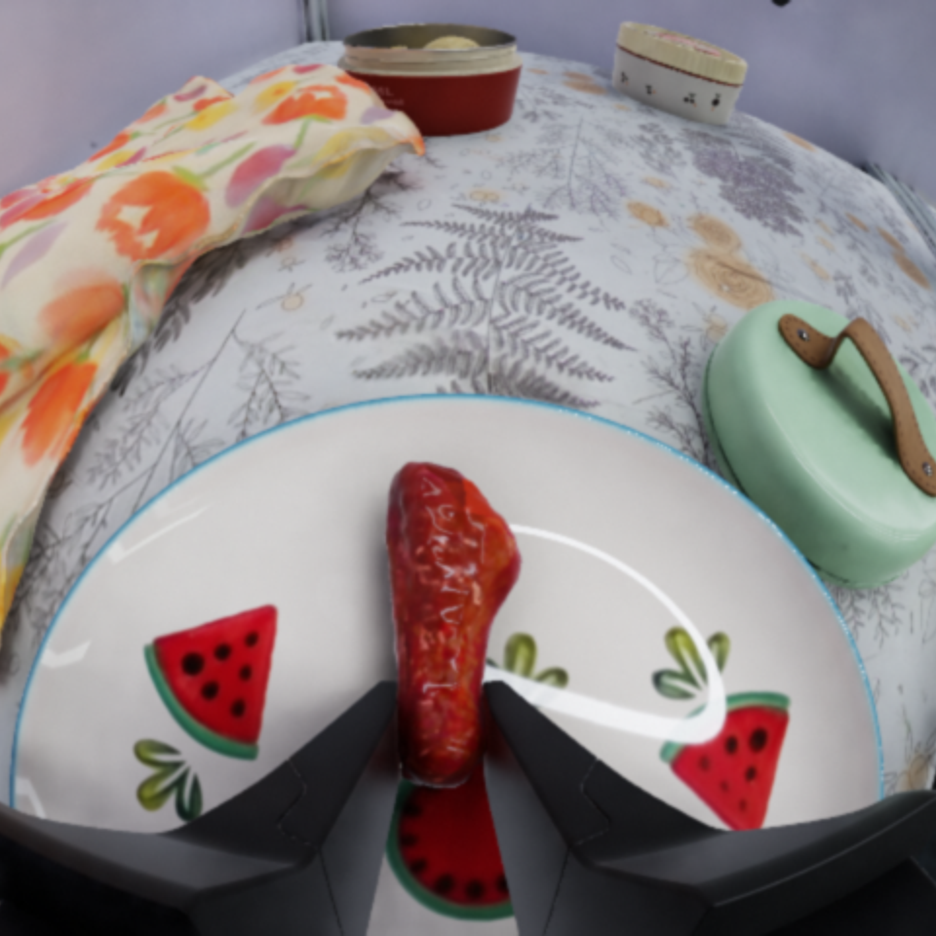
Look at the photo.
How far should you strafe to line up with the floral cloth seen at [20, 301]? [centimetres] Round it.
=> left: 15
How far away from the fingertips is the green lid seen at [814, 461]? [centimetres] Round it.
=> 12
How far does the arm still need to advance before the fingertips are even with the white lunch box seen at [673, 84]? [centimetres] Round it.
=> 23
Tell me the sideways offset of the white lunch box seen at [673, 84] relative to the end effector. [centimetres] Round it.
=> right: 19
